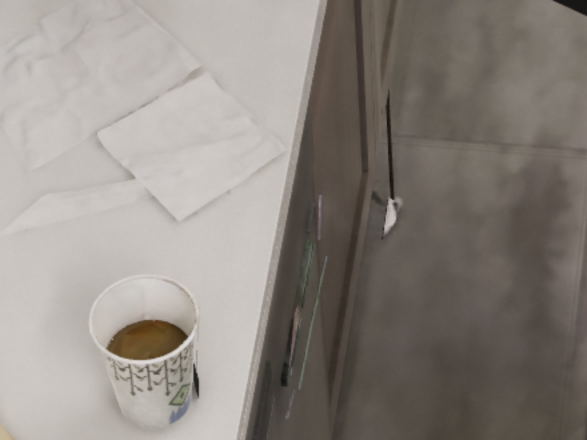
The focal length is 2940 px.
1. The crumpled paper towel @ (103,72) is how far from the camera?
2.69 metres
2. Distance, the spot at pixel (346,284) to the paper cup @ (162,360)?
1.06 metres
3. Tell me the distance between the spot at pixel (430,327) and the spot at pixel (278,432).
0.86 metres
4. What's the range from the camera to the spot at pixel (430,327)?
3.55 metres
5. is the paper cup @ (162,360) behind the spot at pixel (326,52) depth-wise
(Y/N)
N
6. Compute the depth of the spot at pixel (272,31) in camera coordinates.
2.71 metres
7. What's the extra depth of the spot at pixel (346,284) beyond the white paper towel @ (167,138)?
0.76 metres
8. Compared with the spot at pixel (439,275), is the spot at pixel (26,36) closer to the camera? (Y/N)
Y
